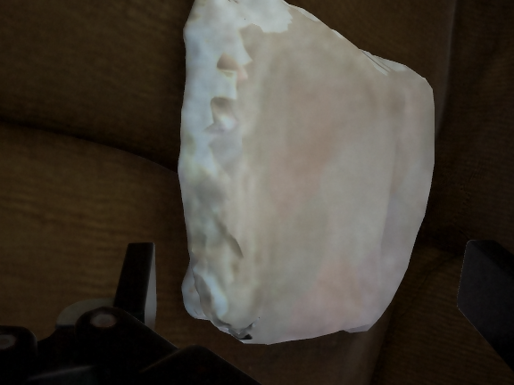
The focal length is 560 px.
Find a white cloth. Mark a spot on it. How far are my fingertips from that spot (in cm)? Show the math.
Where the fingertips would meet: at (298, 251), depth ≈ 16.8 cm
White cloth: at (286, 124), depth ≈ 19.6 cm
Ahead = object depth - fingertip depth = 19.6 - 16.8 = 2.8 cm
Right of the fingertips ≈ 0.1 cm
Down from the fingertips ≈ -4.2 cm
Total distance = √(ahead² + right² + down²) = √(2.8² + 0.1² + (-4.2)²) = 5.0 cm
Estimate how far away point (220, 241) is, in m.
0.172
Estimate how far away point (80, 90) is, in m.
0.193
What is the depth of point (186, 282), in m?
0.219
